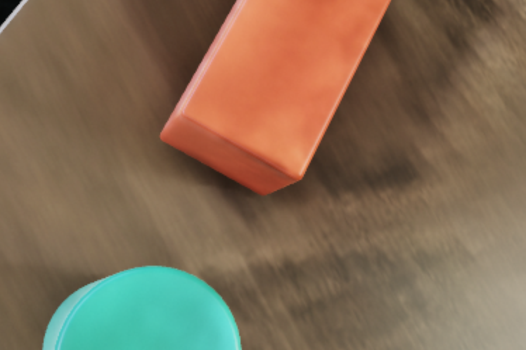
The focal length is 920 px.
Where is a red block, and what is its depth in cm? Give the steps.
Pixel: (260, 68)
Edges: (232, 9), (351, 77)
Span in the image = sqrt((351 - 232)^2 + (77 - 9)^2) = 137 px
Actual span ≈ 2.9 cm
Depth = focal length * actual span / span in the image = 920 * 2.9 / 137 = 19.5 cm
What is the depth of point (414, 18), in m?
0.239
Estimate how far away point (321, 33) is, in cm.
19.4
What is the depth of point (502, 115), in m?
0.241
